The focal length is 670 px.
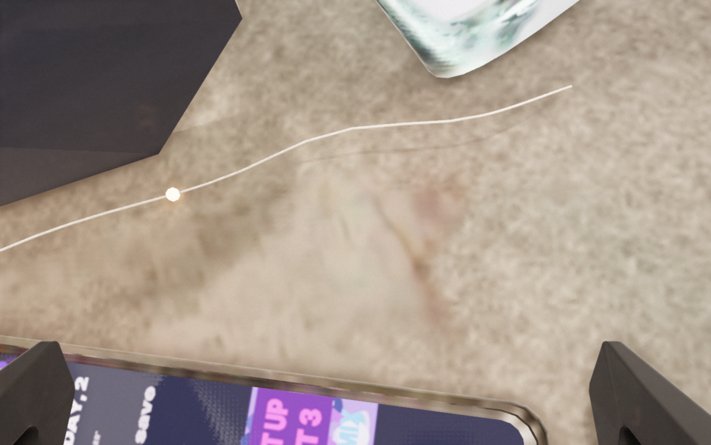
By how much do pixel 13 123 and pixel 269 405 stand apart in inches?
3.24

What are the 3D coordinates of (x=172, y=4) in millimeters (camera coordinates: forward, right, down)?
(135, -37, -44)

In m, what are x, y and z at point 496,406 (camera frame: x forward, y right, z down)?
(0.136, 0.029, 0.037)

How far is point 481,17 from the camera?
0.504 ft

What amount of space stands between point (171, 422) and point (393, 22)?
102 millimetres

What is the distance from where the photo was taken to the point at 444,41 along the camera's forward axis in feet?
0.514

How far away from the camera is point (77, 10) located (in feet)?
0.418

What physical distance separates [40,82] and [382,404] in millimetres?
98

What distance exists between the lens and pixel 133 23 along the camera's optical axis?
0.136m

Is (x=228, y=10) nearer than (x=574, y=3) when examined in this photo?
Yes

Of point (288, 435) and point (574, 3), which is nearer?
point (288, 435)

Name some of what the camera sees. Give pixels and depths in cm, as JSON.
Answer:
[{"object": "fairy lights", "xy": [174, 193], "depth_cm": 16.8}]

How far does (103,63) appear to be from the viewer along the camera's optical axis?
142mm

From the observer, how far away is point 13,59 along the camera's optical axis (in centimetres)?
13.2

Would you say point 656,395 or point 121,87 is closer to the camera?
point 656,395

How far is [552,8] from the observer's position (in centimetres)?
16.5

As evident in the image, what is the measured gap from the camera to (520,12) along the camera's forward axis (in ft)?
0.519
